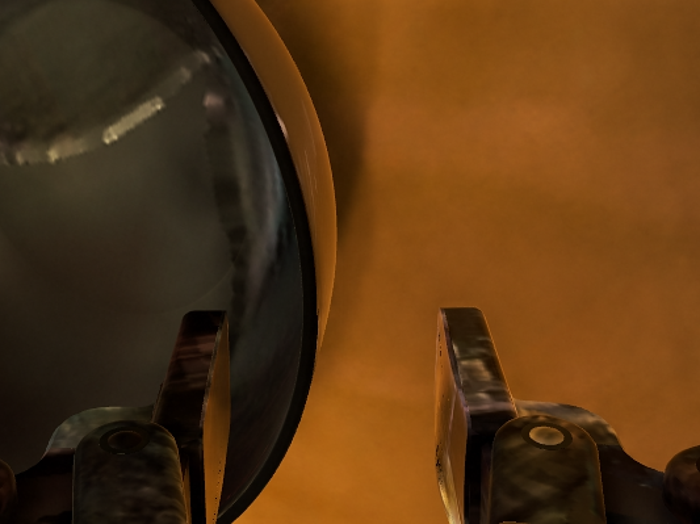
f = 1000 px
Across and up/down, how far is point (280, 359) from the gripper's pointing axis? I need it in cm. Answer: left: 1.1 centimetres, down: 3.8 centimetres
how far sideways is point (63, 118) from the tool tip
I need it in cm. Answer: left: 6.9 centimetres
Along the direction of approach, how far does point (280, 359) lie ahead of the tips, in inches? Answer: 2.8 inches
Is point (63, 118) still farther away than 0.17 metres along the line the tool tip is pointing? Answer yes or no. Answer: no
